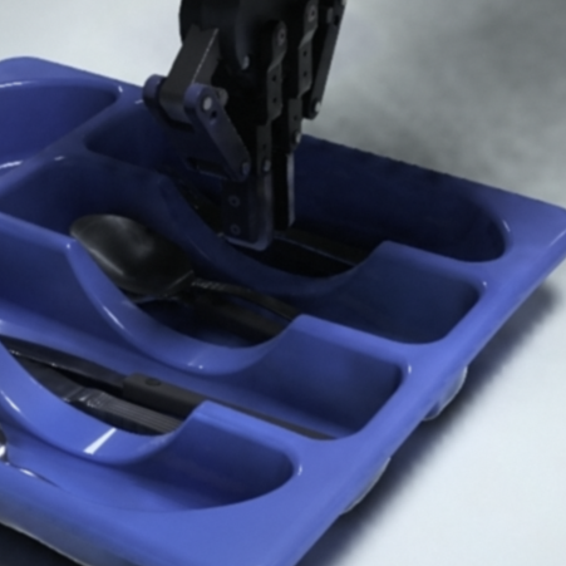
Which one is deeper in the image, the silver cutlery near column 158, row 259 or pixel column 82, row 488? silver cutlery near column 158, row 259
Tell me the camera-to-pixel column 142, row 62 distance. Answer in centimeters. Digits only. 91.8
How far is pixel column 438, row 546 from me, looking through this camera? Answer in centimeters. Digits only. 54.6
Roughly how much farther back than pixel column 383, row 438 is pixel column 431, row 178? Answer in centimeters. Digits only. 16.1
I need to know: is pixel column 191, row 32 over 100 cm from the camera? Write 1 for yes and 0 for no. 0
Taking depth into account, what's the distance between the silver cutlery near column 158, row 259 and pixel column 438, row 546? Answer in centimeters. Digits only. 21.9
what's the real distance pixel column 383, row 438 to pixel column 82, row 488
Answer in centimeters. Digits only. 12.8
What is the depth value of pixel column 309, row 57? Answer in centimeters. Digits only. 60.2
